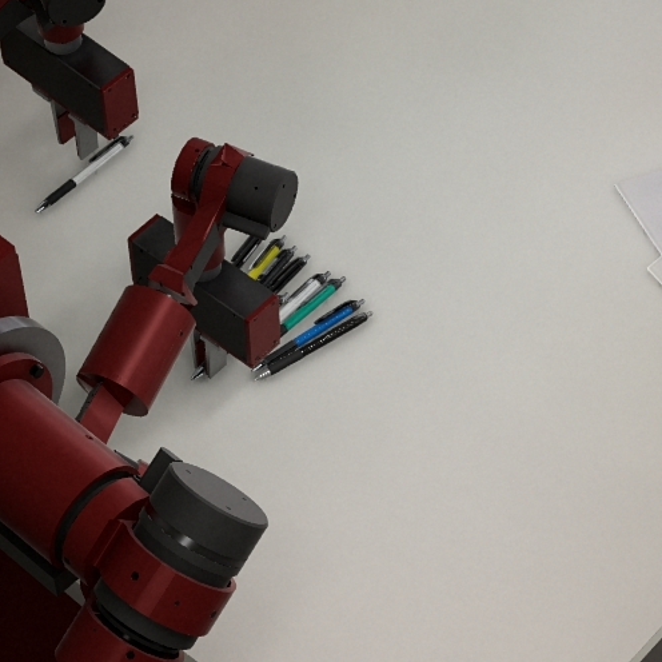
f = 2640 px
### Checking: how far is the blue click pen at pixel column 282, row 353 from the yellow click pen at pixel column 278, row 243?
0.5 ft.

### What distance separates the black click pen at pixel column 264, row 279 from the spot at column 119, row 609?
2.9 ft.

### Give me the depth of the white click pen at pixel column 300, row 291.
8.9 ft.

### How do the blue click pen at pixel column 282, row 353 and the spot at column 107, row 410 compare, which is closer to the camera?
The spot at column 107, row 410.

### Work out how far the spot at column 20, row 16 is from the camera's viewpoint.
8.3 ft.

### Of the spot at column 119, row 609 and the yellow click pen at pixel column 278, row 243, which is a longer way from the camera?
The yellow click pen at pixel column 278, row 243.

